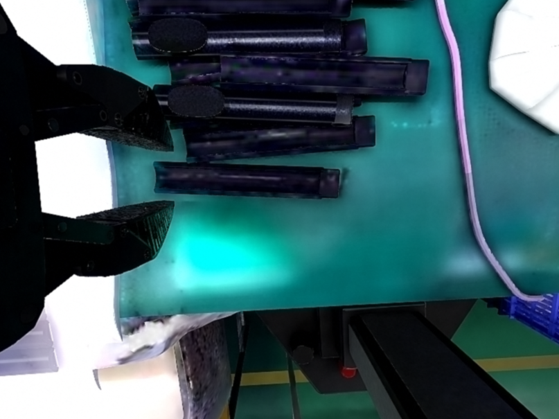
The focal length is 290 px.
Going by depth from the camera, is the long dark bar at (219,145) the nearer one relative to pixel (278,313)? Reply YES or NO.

YES

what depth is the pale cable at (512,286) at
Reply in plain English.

The depth is 0.220 m.

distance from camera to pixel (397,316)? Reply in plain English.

That's 0.577 m.

